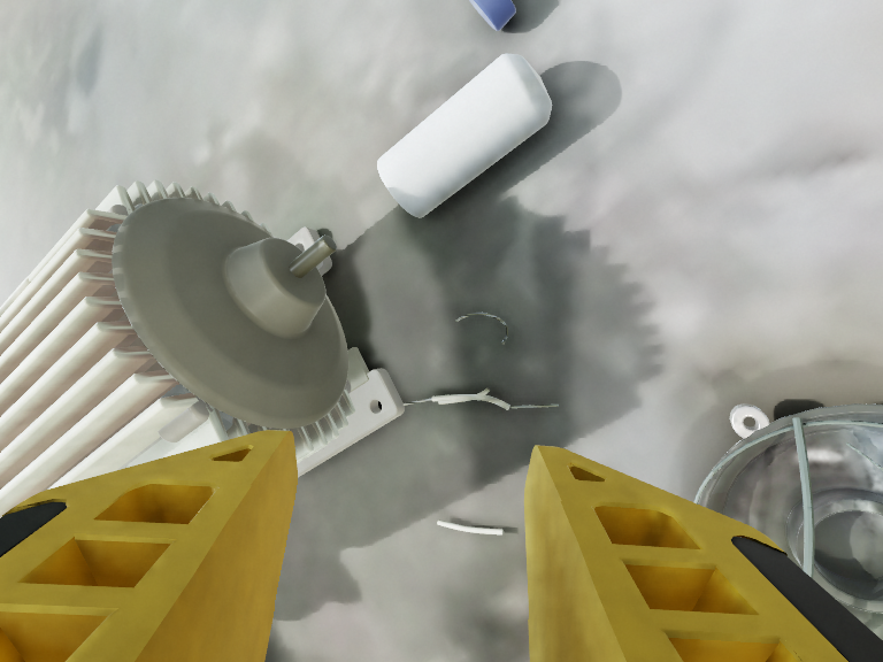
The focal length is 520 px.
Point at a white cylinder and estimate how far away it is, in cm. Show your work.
Position in the image: (437, 175)
Edge pixels: (394, 197), (540, 75)
Span in pixels = √((540 − 394)² + (197 − 75)²) = 190 px
Real span ≈ 9.9 cm
Depth = focal length × real span ÷ span in pixels = 520 × 9.9 ÷ 190 = 27.1 cm
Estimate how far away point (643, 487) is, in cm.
7.6
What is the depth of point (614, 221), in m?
0.281
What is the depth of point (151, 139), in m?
0.450
